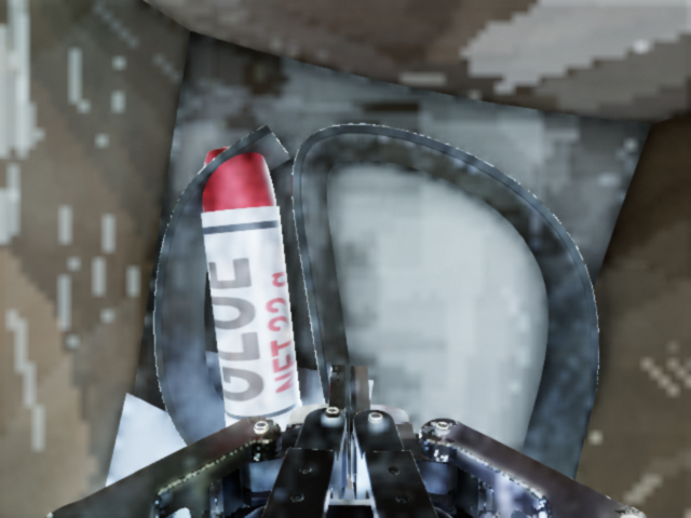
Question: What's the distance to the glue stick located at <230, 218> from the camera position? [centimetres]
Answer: 20.4 centimetres

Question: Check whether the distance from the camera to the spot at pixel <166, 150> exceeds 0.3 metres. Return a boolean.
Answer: false

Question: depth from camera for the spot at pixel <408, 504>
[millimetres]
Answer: 98 millimetres

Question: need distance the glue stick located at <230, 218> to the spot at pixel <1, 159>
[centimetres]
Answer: 8.9 centimetres

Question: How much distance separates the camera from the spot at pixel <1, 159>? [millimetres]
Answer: 124 millimetres

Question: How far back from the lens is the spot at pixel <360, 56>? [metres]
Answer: 0.189 metres

